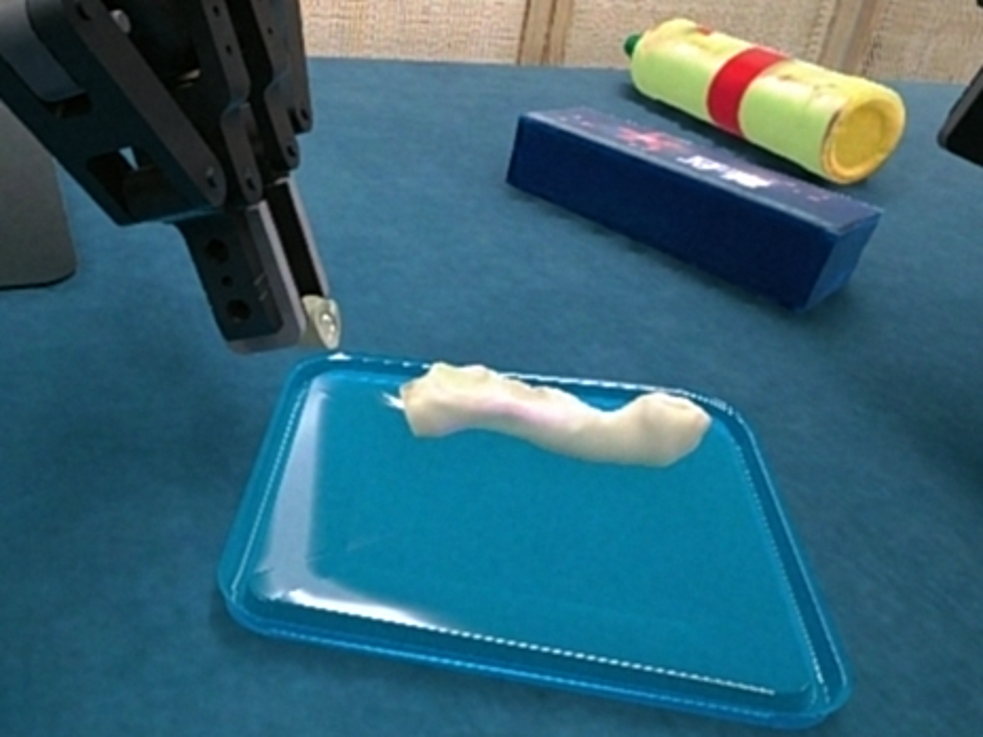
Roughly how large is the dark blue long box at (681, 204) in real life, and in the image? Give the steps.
Physical size ~ 16.5 cm
Edges: (513, 146), (856, 266)
Size in pixels = sqrt((856 - 513)**2 + (266 - 146)**2) = 363 px
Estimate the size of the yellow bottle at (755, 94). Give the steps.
Physical size ~ 19.3 cm
Edges: (634, 49), (895, 147)
Size in pixels = sqrt((895 - 634)**2 + (147 - 49)**2) = 279 px
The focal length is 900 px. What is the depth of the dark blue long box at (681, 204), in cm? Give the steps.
Distance from the camera = focal length * physical size / size in pixels = 900 * 16.5 / 363 = 40.9 cm
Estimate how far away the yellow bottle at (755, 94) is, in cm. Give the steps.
Distance from the camera = focal length * physical size / size in pixels = 900 * 19.3 / 279 = 62.3 cm
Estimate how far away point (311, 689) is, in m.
0.18
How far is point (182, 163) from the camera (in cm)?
18.5
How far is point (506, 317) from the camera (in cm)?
33.9
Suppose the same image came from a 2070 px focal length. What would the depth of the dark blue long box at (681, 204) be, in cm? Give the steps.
Distance from the camera = focal length * physical size / size in pixels = 2070 * 16.5 / 363 = 94.1 cm
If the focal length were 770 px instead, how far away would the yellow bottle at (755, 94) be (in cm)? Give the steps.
Distance from the camera = focal length * physical size / size in pixels = 770 * 19.3 / 279 = 53.3 cm
